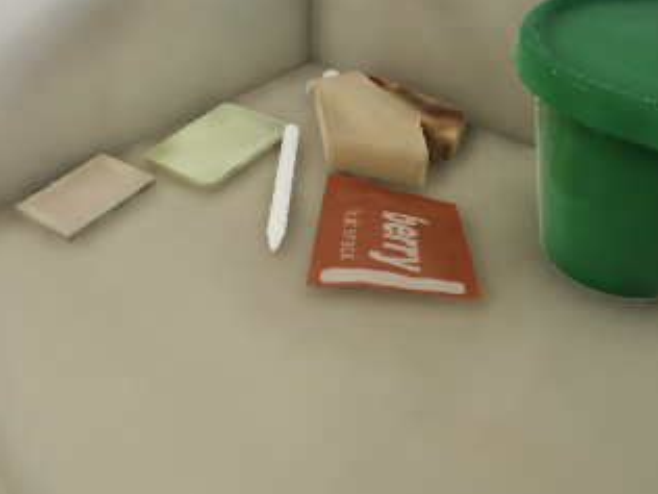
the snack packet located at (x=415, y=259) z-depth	206 mm.
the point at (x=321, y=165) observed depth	256 mm.
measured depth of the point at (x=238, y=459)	153 mm.
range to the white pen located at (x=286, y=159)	244 mm.
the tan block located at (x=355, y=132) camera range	247 mm.
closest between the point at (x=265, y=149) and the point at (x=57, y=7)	The point at (x=57, y=7).
